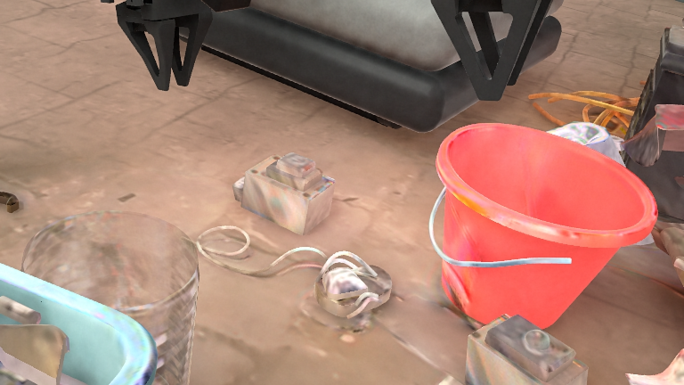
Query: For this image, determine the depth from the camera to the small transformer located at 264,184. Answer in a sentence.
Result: From the viewpoint of this photo, the small transformer located at 264,184 is 713 millimetres away.
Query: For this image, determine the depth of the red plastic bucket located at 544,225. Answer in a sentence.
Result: From the viewpoint of this photo, the red plastic bucket located at 544,225 is 544 millimetres away.
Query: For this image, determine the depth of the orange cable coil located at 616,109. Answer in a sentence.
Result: From the viewpoint of this photo, the orange cable coil located at 616,109 is 1031 millimetres away.
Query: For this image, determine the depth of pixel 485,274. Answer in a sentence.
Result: From the viewpoint of this photo, pixel 485,274 is 606 millimetres away.
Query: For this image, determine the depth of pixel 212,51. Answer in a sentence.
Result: From the viewpoint of this photo, pixel 212,51 is 1081 millimetres away.
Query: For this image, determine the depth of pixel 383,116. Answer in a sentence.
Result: From the viewpoint of this photo, pixel 383,116 is 884 millimetres away.
